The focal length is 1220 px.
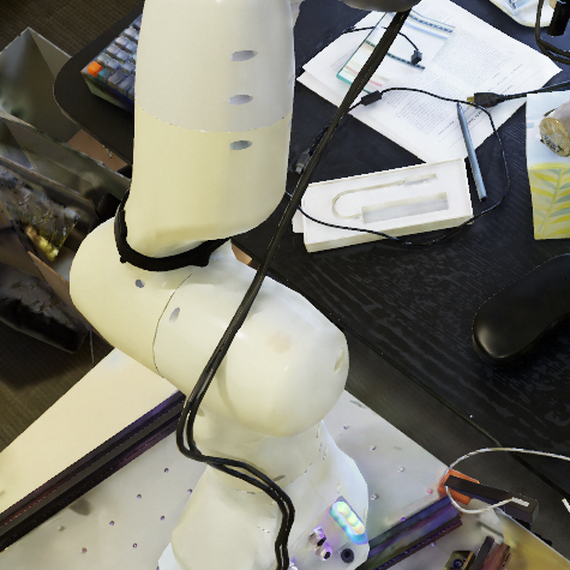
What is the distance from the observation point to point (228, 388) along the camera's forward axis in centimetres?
89.1

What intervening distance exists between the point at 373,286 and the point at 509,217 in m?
0.183

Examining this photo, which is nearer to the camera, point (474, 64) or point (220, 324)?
point (220, 324)

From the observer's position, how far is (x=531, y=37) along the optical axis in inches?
63.70

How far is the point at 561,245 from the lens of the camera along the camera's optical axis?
1415 millimetres

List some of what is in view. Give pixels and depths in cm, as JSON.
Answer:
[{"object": "black eyeglass case", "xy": [513, 319], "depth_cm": 131.9}]

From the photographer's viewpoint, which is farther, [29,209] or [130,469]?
[29,209]

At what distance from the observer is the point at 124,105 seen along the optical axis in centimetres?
170.4

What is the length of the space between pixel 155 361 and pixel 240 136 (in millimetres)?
210

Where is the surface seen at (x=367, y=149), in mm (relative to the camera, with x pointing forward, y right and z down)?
(1571, 106, -174)

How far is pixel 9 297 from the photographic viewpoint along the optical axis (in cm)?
238.3

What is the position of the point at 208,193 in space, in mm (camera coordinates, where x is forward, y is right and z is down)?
(841, -52, -62)

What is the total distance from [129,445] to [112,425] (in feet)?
0.234

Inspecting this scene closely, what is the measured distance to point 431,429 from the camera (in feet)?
7.017

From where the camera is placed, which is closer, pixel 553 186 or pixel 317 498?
pixel 317 498

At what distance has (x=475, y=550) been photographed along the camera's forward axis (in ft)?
3.901

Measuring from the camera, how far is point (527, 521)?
118.3cm

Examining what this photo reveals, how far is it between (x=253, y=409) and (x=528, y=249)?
632 mm
